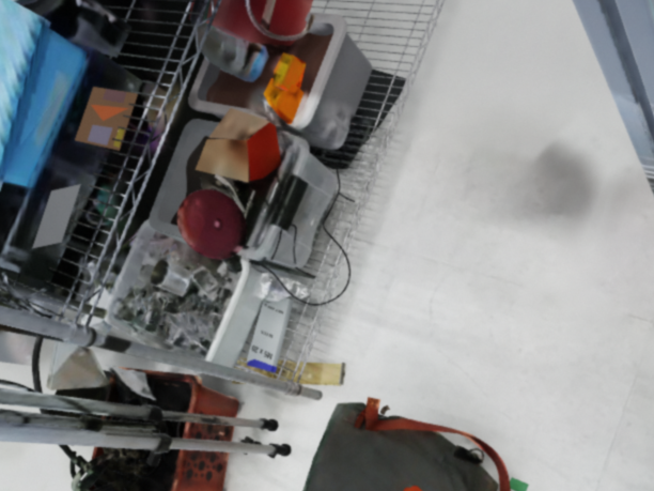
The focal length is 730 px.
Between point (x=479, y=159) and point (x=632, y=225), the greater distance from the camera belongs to point (x=479, y=159).
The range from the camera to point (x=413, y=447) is 4.7 ft.
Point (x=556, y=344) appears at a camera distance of 4.9 ft.
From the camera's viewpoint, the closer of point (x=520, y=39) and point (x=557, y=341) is point (x=557, y=341).
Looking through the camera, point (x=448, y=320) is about 5.4 ft away.
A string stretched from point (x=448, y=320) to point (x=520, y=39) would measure 2.3 ft.
